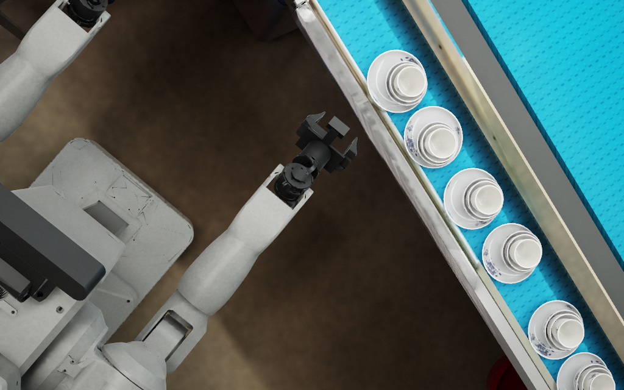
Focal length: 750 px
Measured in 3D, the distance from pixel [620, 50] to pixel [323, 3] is 3 ft.
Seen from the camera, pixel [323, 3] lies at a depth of 6 ft.
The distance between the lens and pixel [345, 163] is 5 ft.
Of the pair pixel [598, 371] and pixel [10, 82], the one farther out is pixel [598, 371].
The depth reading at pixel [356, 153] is 5 ft.
